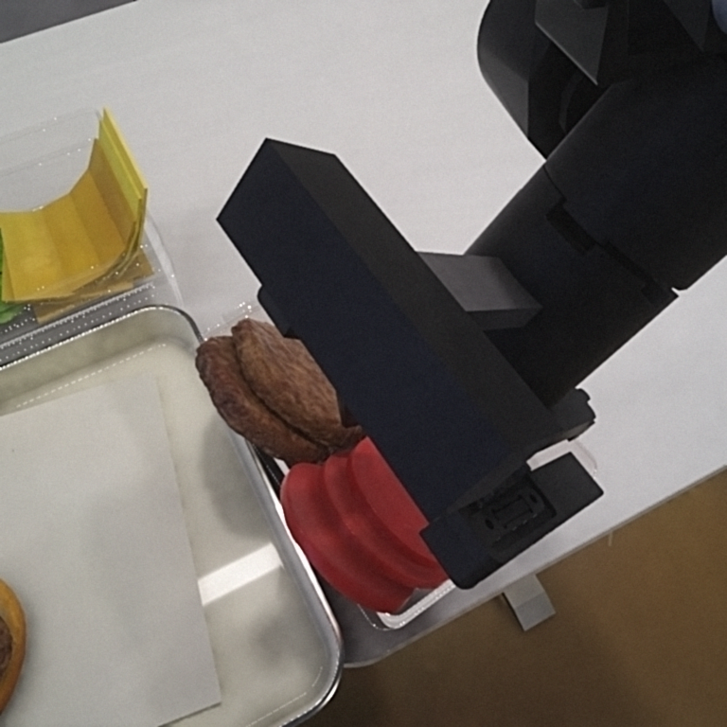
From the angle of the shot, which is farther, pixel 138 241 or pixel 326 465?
pixel 138 241

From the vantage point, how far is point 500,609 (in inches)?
45.24

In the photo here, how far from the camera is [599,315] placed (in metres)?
0.193

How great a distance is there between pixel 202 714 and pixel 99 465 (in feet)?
0.492

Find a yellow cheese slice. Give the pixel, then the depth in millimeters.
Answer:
[80,231], 446 millimeters

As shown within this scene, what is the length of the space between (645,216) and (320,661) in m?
0.273

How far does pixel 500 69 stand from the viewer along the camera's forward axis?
237mm

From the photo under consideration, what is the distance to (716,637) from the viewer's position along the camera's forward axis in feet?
3.661

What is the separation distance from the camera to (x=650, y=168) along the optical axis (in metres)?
0.173

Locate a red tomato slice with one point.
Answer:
(351, 525)

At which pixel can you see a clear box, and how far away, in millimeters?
(43, 335), 401 millimeters

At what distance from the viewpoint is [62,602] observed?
0.367 meters

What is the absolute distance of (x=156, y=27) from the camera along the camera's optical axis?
2.029 ft

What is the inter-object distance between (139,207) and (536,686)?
99.9cm

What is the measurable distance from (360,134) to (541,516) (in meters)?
0.400

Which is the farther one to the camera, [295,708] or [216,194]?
[216,194]

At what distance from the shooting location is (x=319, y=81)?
1.884ft

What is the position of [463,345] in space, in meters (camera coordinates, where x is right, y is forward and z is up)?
(0.021, 0.145, 0.004)

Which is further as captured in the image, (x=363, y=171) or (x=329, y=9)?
(x=329, y=9)

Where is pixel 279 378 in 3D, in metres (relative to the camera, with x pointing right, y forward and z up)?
(-0.043, 0.350, -0.007)
